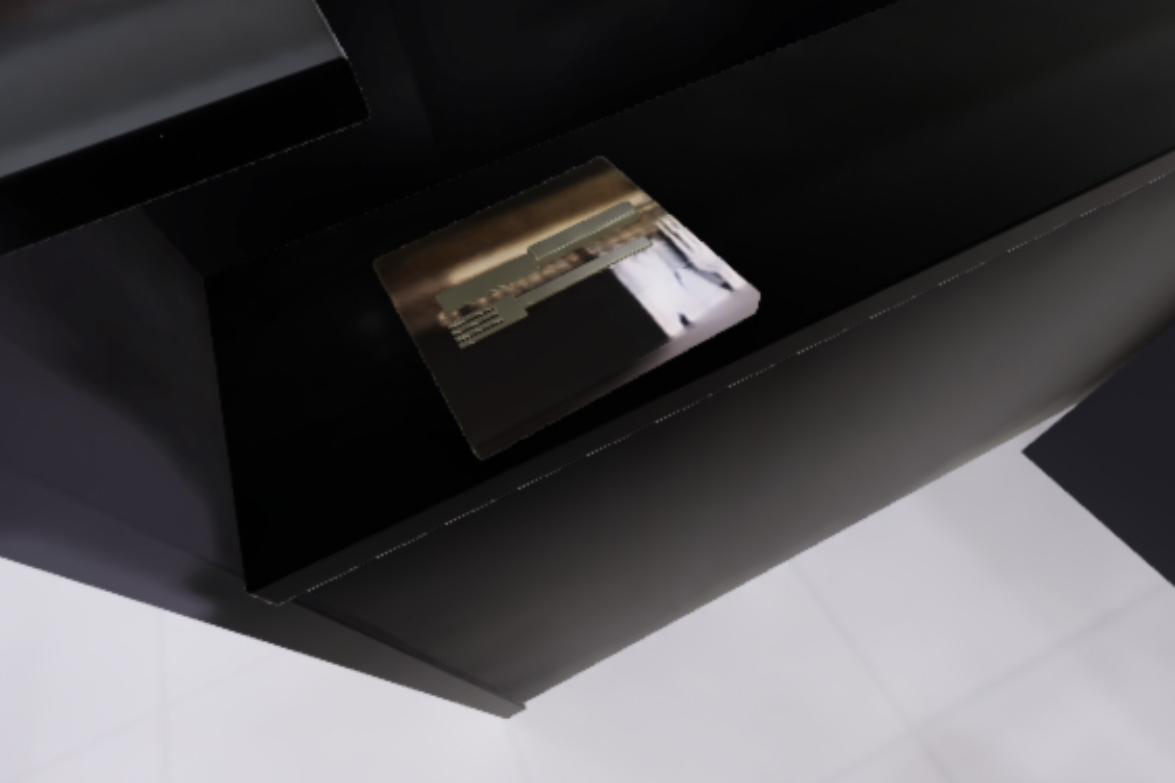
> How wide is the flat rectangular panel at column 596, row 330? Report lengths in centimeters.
~18.5 centimetres
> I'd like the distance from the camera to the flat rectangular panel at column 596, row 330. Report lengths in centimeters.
~31.3 centimetres
